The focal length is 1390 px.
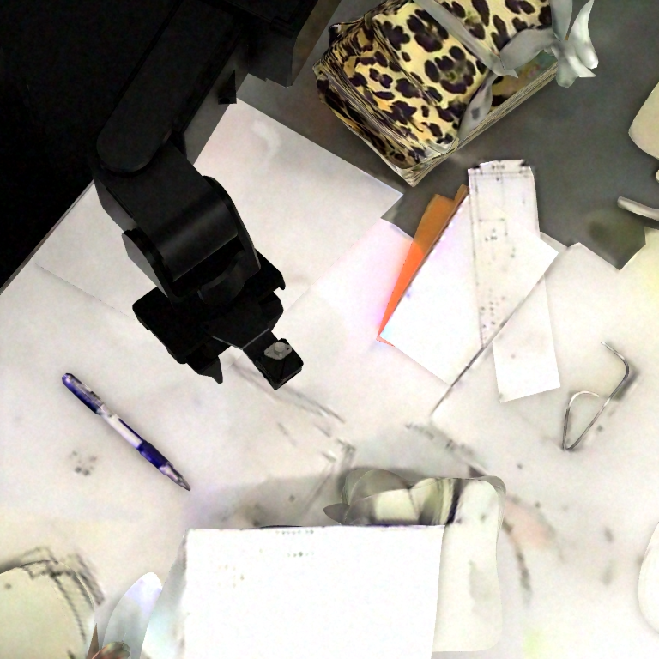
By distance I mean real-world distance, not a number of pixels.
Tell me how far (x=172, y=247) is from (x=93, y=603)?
0.408 meters

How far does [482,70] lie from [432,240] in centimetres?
18.6

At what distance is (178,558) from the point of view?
111.8cm

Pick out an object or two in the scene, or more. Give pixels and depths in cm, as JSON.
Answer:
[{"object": "orange card", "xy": [441, 208], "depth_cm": 129.8}, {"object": "blue pen", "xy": [100, 409], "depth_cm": 123.0}, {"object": "wavy off-white strip", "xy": [637, 208], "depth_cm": 131.0}, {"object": "white sheet", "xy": [473, 291], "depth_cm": 128.5}, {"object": "white paper", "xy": [517, 372], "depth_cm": 127.7}]

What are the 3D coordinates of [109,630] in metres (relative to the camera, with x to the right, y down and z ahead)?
(-0.192, 0.262, 1.207)

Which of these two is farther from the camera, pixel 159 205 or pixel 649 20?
pixel 649 20

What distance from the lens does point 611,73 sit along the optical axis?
1339 mm

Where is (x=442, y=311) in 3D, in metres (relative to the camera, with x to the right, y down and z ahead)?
(0.104, -0.016, 1.279)

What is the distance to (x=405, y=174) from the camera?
1.239m

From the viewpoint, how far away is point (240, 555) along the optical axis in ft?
3.670

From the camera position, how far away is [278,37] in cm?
100.9

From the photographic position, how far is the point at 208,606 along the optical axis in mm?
1112

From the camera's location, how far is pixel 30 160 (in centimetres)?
144.7

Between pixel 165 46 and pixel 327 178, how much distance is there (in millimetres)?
333

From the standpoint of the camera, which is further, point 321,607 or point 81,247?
point 81,247

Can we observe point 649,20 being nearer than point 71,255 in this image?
No

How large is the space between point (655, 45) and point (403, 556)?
0.577m

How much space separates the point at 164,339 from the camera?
1027 mm
